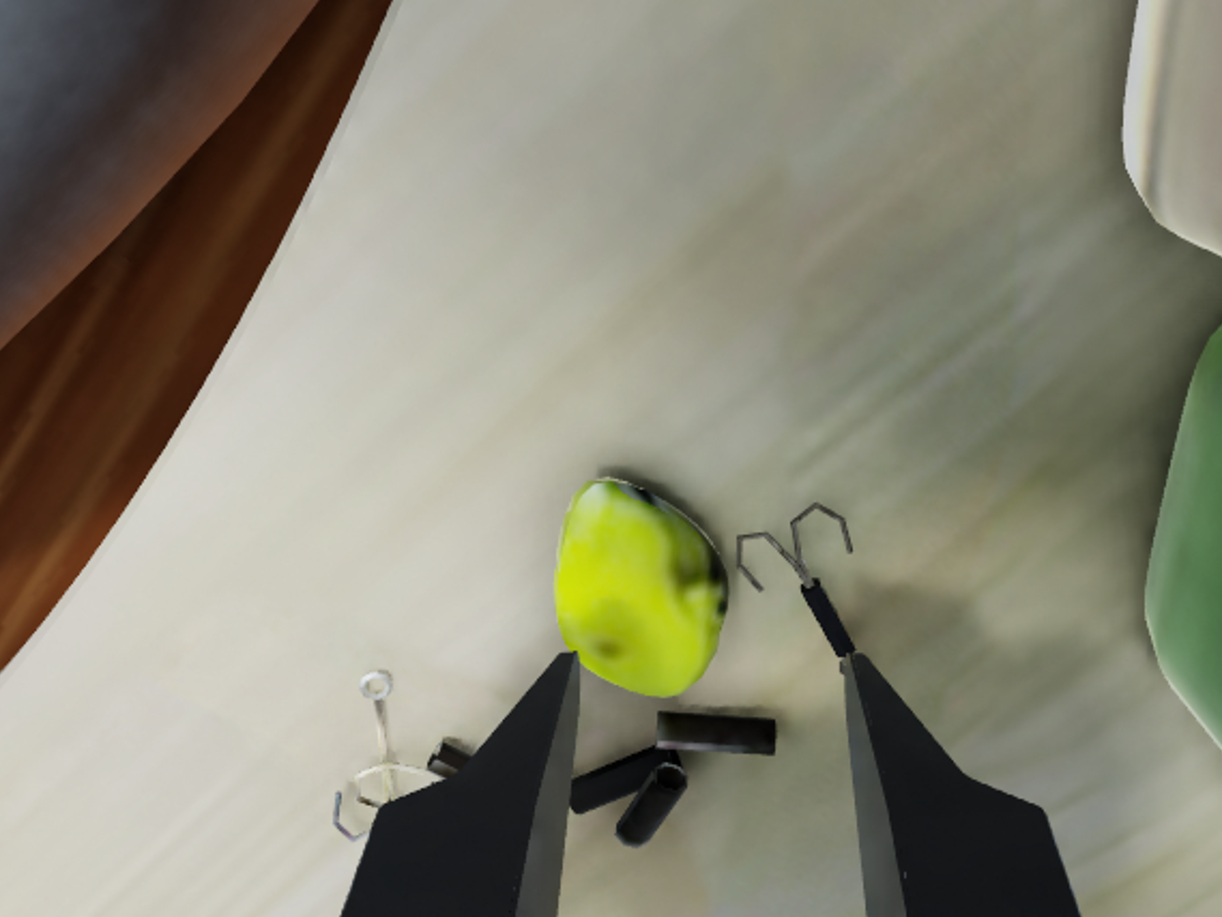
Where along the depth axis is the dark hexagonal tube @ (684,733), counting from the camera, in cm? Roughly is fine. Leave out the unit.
17
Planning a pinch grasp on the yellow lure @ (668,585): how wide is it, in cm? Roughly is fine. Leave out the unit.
2
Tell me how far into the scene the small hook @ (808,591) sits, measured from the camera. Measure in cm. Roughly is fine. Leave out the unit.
17
